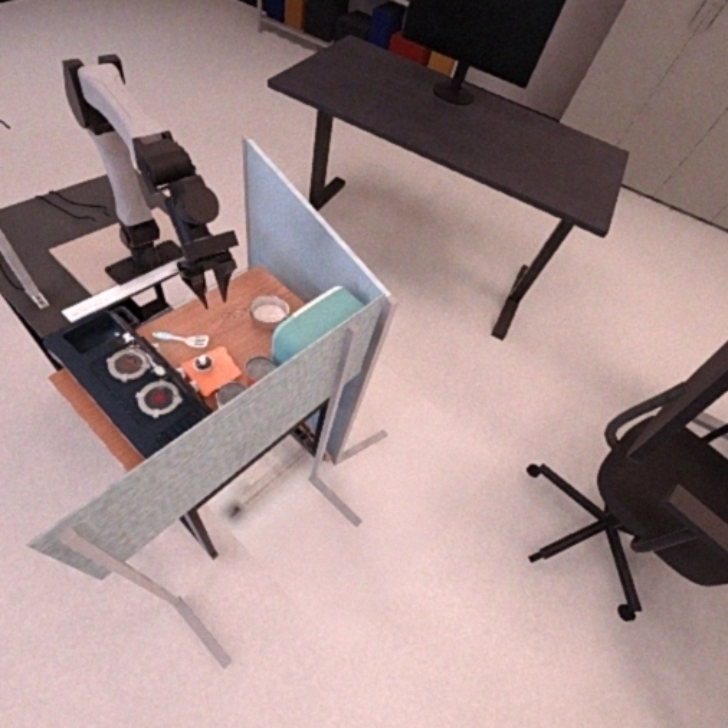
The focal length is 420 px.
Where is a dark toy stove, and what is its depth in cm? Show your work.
Location: (105, 369)
Edges: (96, 404), (159, 348)
Apparent size = √((159 − 96)² + (404 − 348)²) = 84 px
Real size ≈ 18.2 cm
Distance from the camera = focal length × real size ÷ apparent size = 420 × 18.2 ÷ 84 = 91.0 cm
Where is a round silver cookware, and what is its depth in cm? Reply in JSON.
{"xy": [264, 317], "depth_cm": 108.3}
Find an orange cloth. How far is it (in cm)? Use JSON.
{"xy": [219, 357], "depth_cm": 98.7}
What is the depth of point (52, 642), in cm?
124.1
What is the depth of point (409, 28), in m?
1.82
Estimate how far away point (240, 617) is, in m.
1.35
